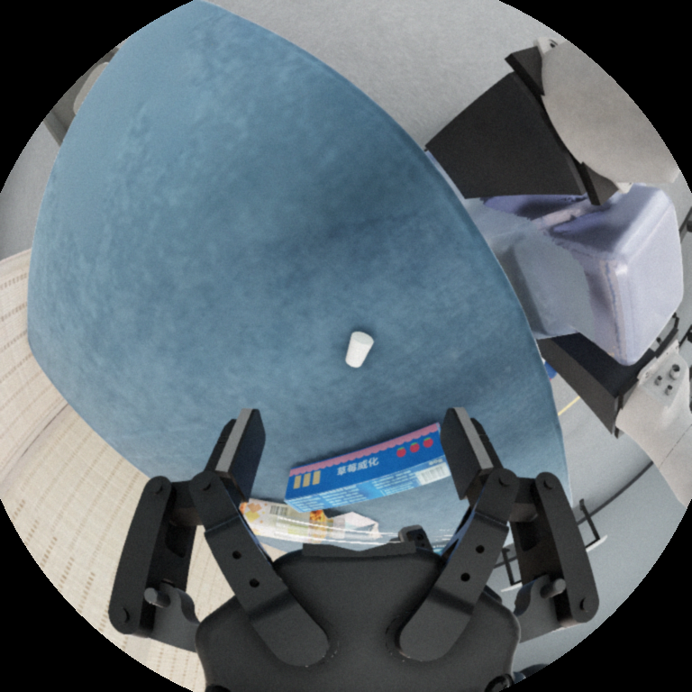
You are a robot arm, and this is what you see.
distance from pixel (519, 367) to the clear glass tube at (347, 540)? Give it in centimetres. Around 24.5 centimetres.
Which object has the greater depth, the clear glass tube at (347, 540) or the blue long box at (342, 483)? Looks like the blue long box.
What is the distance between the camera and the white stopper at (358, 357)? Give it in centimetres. The depth is 22.4 centimetres.
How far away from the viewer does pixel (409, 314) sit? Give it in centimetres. Close to 22.3 centimetres.
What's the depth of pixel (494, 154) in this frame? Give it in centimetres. Roughly 24.3 centimetres from the viewpoint.
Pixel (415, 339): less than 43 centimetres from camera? Yes.
